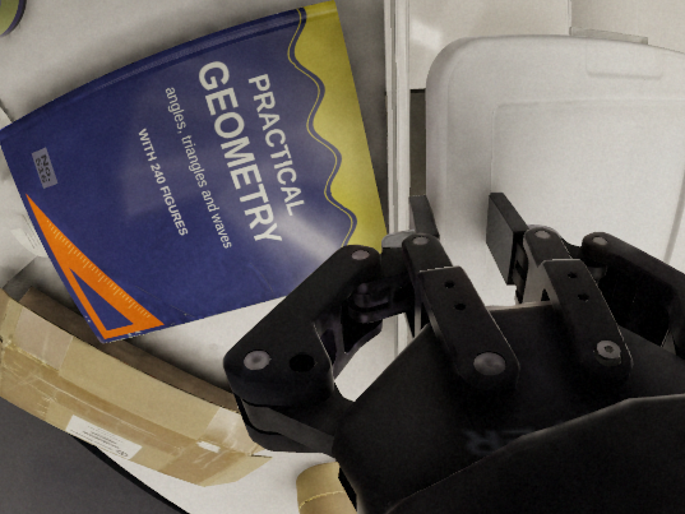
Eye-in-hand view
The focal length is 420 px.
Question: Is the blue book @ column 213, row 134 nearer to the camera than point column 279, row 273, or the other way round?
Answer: blue book @ column 213, row 134

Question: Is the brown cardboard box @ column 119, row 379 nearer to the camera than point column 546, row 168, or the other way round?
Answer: point column 546, row 168

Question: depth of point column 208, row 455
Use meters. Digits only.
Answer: 0.361

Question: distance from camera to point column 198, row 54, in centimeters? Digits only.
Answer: 20.8

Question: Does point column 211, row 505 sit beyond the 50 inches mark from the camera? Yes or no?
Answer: no

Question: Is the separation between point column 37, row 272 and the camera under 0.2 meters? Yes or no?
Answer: no

